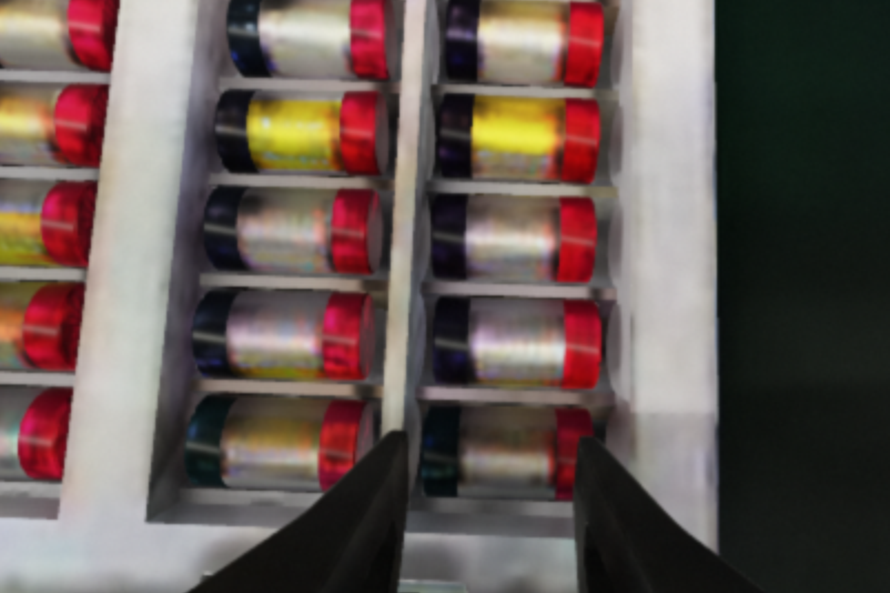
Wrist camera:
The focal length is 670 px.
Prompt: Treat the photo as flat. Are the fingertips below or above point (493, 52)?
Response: The fingertips appear below point (493, 52) in the photo.

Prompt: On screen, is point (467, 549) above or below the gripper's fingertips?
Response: Point (467, 549) appears below the gripper's fingertips in the camera image.

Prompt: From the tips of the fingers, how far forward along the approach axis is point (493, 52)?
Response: Roughly 5.9 cm.

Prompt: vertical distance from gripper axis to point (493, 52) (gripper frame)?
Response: A correction of 6.1 cm up.

